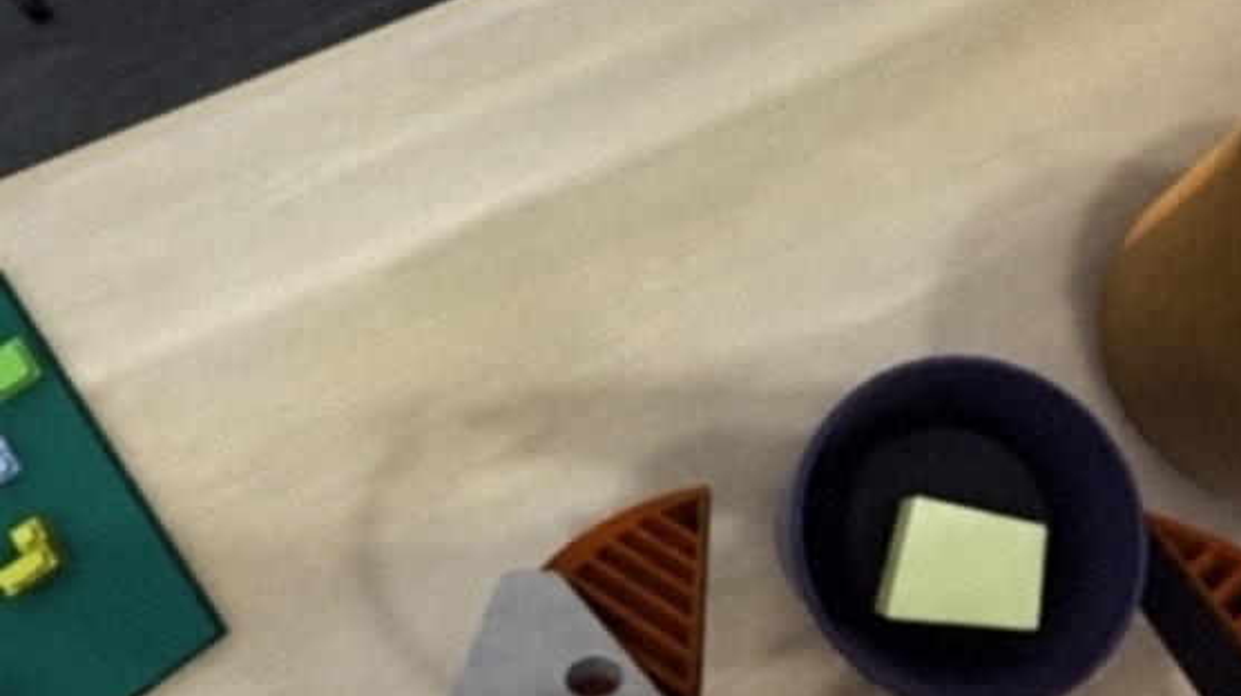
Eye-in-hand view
> which is deeper the bucket at (1226, 288) or the pale green block at (947, 543)
The bucket.
> How wide is the pale green block at (947, 543), so I know how far to open the claw in millimetres?
Roughly 32 millimetres.
> Between the pale green block at (947, 543) and the bucket at (1226, 288), how far is it in millimetres?
Roughly 99 millimetres.
